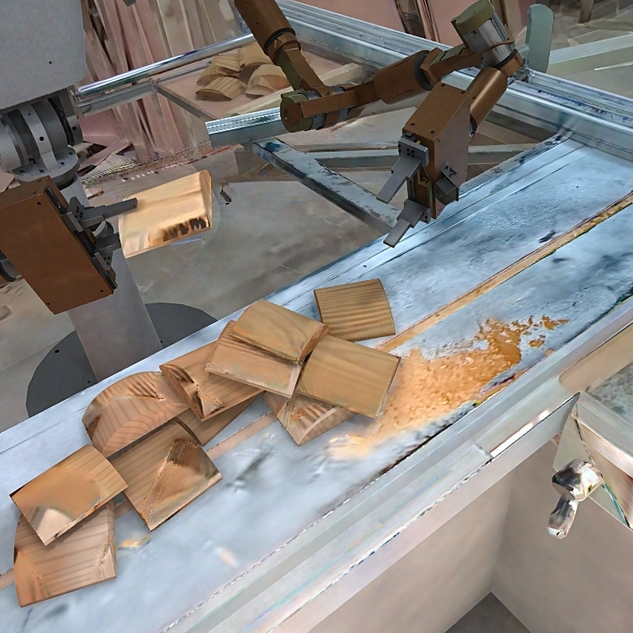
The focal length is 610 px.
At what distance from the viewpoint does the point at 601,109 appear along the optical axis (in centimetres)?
120.7

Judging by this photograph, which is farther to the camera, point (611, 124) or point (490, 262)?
point (611, 124)

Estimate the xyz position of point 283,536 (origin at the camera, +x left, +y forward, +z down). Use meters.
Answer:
(0.036, 0.666, 0.238)

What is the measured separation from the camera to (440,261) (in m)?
1.001

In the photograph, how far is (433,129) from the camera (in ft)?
2.321

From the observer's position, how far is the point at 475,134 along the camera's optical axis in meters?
2.103

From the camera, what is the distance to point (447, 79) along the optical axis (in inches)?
57.74

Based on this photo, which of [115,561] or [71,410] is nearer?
[115,561]

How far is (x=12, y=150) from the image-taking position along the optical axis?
3.625ft

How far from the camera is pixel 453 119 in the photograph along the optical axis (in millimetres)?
717

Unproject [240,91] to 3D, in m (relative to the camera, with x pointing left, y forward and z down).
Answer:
(0.211, 1.699, -0.624)

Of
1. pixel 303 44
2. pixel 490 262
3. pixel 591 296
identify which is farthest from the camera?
pixel 303 44

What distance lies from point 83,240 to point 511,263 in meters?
0.639

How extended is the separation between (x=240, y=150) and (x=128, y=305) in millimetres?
1037

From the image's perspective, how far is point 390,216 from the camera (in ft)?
3.932

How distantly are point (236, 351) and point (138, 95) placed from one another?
54.28 inches

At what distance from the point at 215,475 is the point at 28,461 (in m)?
0.251
